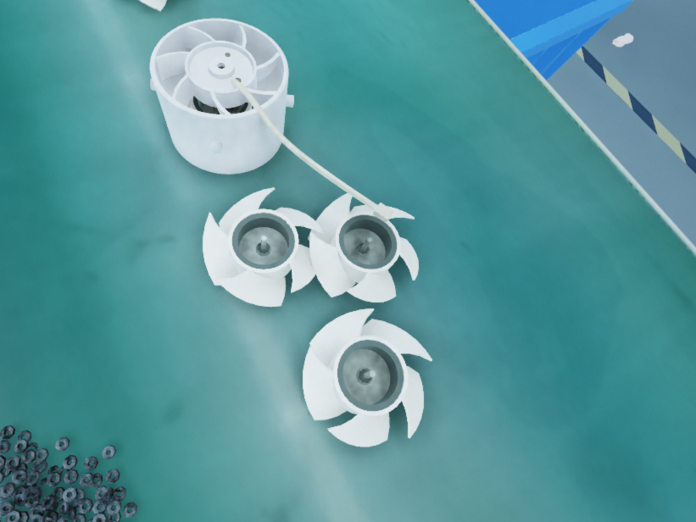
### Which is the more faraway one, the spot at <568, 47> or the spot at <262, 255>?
The spot at <568, 47>.

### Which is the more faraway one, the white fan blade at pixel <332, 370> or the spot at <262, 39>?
The spot at <262, 39>.

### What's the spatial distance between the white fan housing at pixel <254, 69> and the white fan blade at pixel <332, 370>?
Approximately 113 mm.

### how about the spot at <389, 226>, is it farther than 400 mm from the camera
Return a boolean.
False

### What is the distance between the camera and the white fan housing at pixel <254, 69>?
Approximately 136 mm.

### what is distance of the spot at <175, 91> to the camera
Approximately 125 mm.

